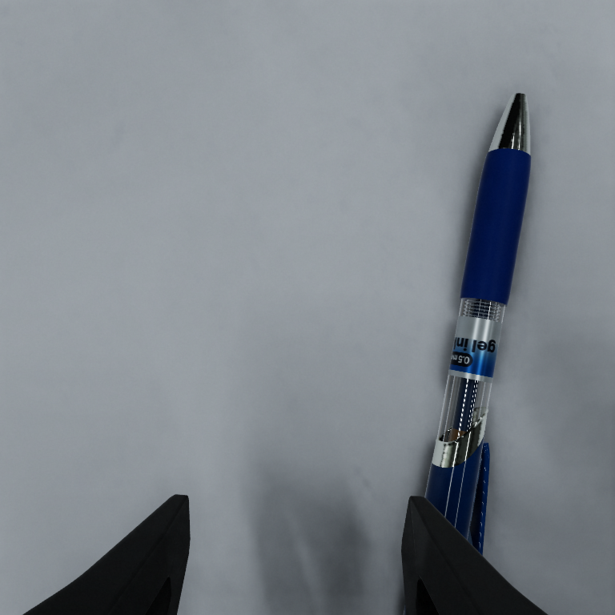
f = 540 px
Prompt: To center point (42, 28) on the gripper's axis, what sideways and vertical motion is required?
Response: 2.8 inches to the left / 3.7 inches up

Prompt: How far forward until the jaws are level with the blue click pen?
Response: 1.1 inches

Prompt: To aim the TCP right at the blue click pen, is that up or down in the image?
Response: up

Prompt: In gripper terms, how much left/right and up/down until the tool tip points at point (33, 552)?
Response: 2.7 inches to the left / 1.1 inches down

Prompt: Tell me the horizontal and vertical moves to align the end effector with point (340, 360).
Response: 0.4 inches to the right / 0.6 inches up

